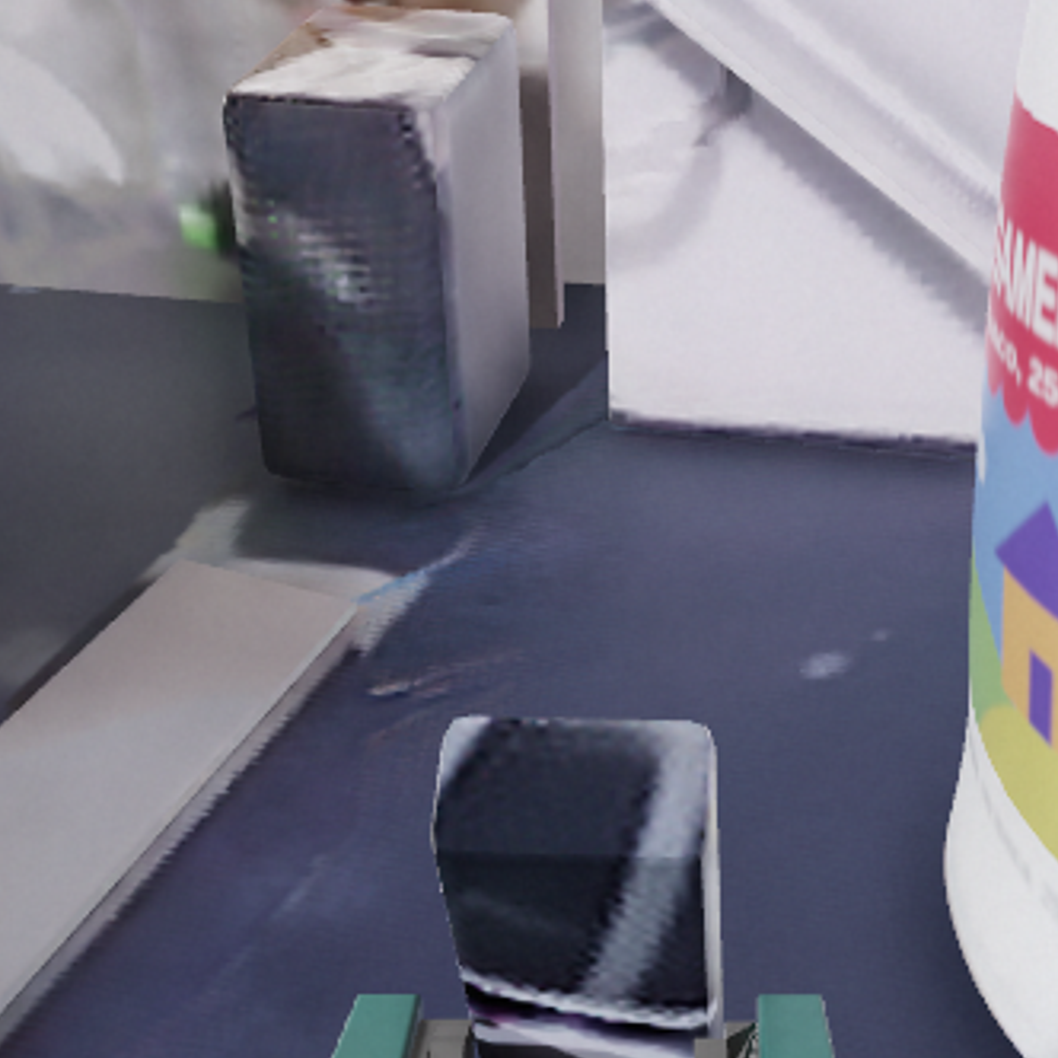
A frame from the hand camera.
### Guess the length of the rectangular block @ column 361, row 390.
roughly 7.6 cm

